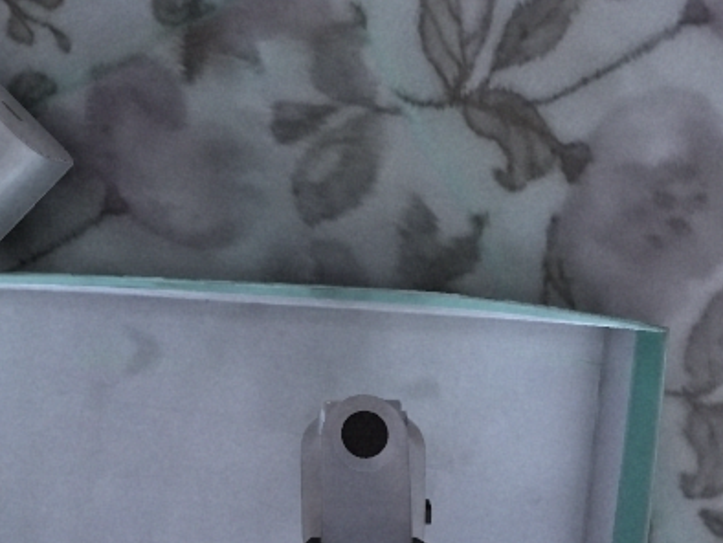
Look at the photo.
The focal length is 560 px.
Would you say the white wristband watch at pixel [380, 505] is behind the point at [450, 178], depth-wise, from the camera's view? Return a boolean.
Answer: false
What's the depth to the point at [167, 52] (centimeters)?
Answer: 18.3 centimeters
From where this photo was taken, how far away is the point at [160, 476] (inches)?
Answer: 7.6 inches
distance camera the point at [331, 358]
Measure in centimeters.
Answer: 19.3 centimeters
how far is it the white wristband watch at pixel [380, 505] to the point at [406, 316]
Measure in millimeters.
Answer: 85 millimeters
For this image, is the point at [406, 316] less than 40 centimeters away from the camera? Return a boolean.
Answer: true
